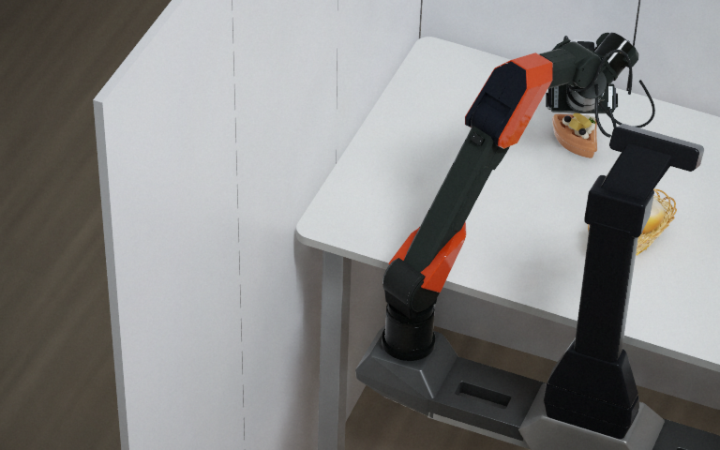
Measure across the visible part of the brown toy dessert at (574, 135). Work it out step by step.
True size ≈ 7.5 cm
Edge pixels: (555, 135), (597, 135)
Apparent size = 597 − 555 = 42 px
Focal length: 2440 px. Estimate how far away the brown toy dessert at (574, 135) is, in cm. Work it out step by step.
Distance from the camera = focal length × true size ÷ apparent size = 2440 × 7.5 ÷ 42 = 435.7 cm
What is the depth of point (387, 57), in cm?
438.3
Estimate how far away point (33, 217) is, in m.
5.231
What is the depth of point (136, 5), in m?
5.786
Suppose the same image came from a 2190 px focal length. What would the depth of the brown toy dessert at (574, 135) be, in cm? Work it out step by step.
Distance from the camera = focal length × true size ÷ apparent size = 2190 × 7.5 ÷ 42 = 391.1 cm
